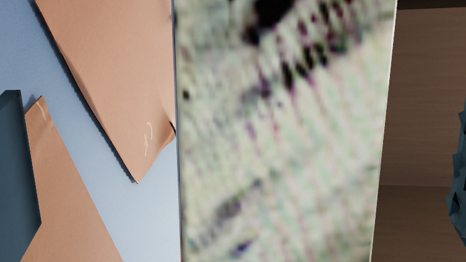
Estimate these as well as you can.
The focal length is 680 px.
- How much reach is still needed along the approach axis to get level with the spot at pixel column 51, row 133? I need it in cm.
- 28.1 cm
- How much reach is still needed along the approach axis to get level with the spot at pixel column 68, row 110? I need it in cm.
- 31.0 cm
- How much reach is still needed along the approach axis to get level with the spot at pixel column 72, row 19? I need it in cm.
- 32.8 cm
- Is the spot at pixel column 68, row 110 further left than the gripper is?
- yes
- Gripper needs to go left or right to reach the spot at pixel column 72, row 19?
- left
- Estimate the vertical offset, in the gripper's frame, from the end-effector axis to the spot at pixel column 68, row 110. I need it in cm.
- down: 10.1 cm
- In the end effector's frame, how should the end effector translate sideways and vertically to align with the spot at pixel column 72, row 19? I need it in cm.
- left: 10.3 cm; down: 5.0 cm
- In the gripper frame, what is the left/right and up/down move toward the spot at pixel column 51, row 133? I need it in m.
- left: 0.110 m; down: 0.105 m
